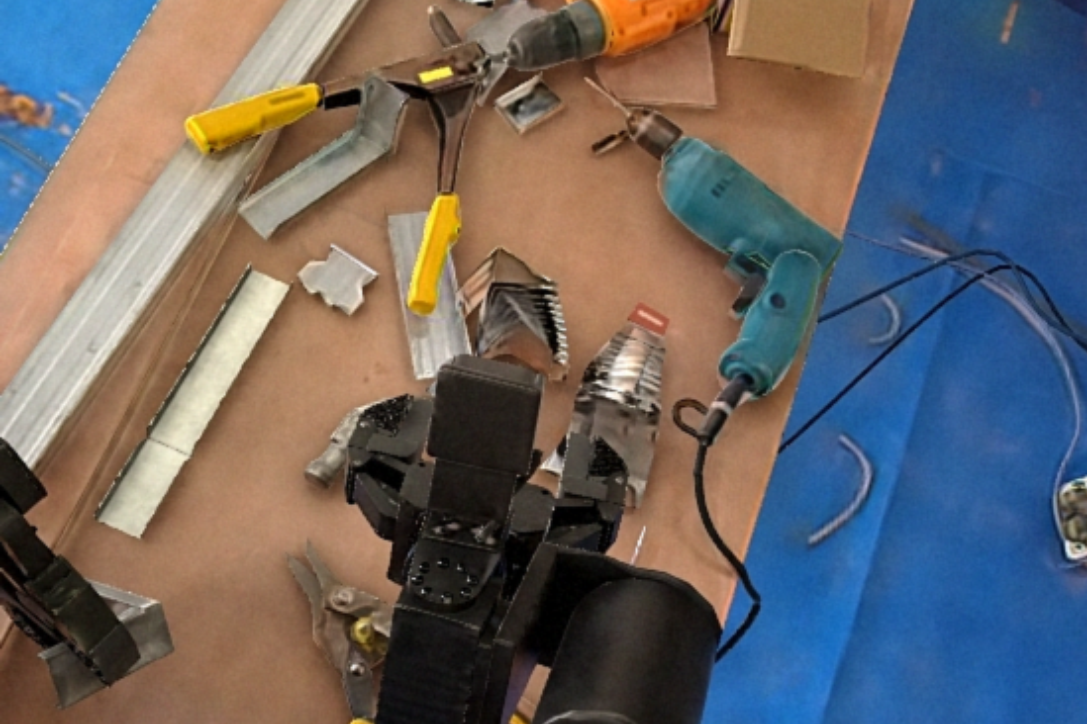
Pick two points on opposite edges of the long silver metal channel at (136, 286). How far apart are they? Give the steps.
Physical size ≈ 5.2 cm
Edges: (99, 260), (160, 303)
Size in pixels = √((160 - 99)² + (303 - 260)²) = 75 px
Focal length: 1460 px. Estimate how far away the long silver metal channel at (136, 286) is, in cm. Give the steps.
Distance from the camera = focal length × physical size / size in pixels = 1460 × 5.2 / 75 = 101.2 cm
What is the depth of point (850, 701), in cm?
183.2
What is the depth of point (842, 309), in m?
2.05
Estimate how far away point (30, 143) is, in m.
1.93
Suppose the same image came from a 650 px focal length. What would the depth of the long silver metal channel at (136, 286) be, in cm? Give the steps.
Distance from the camera = focal length × physical size / size in pixels = 650 × 5.2 / 75 = 45.1 cm
